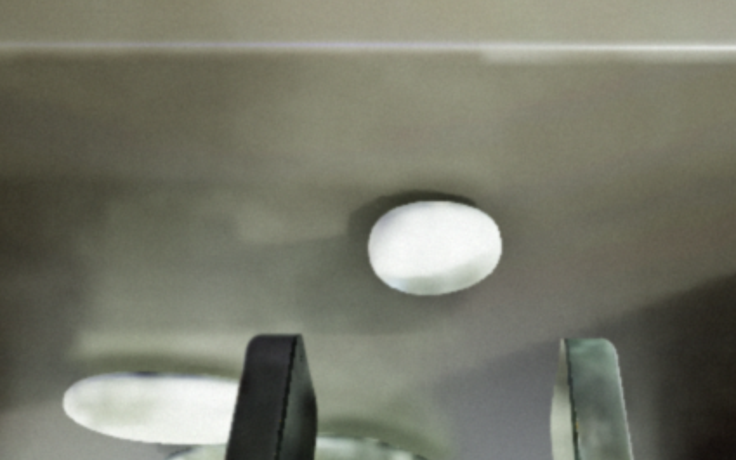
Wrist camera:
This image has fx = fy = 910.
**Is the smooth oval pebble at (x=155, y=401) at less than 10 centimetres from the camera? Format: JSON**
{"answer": false}

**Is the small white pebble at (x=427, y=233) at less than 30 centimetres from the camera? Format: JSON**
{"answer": true}

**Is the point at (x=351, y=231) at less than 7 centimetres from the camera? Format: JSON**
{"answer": false}

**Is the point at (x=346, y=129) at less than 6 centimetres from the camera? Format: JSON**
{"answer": false}

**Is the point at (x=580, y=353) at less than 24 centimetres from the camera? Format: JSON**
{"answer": true}

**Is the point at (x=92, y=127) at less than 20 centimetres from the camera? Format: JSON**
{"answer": true}

